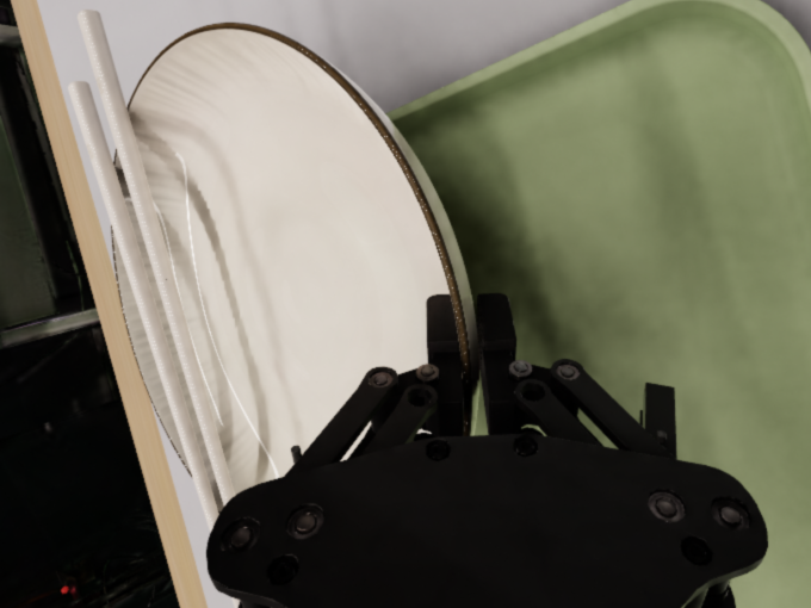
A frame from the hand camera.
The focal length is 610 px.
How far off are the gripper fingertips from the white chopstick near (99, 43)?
0.164 meters.
